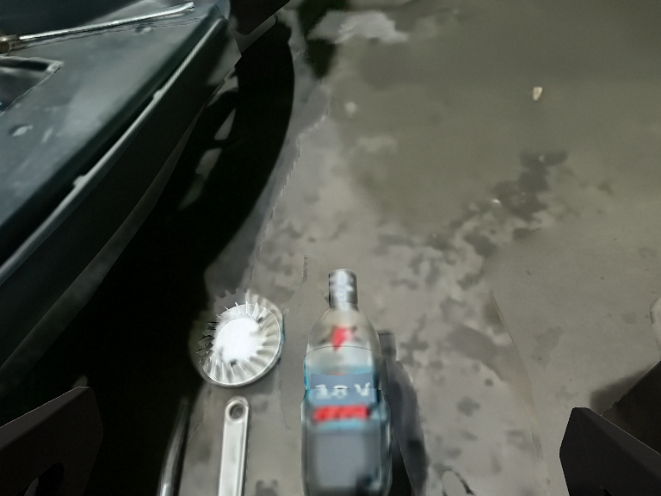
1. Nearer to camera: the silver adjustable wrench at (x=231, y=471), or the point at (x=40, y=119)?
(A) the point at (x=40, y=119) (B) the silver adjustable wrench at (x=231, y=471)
A
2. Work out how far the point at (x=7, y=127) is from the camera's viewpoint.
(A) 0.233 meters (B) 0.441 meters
B
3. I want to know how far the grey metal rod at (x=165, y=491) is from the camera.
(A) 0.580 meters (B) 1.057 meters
A
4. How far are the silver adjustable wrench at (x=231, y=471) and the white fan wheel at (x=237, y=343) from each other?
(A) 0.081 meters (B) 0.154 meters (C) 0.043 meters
B
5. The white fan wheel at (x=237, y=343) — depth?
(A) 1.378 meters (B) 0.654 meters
B
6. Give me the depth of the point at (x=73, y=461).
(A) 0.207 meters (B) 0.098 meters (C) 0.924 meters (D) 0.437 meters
B
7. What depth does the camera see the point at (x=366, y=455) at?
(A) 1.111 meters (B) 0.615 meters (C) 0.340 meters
C
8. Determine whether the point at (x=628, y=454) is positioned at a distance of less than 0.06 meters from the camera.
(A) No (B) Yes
A
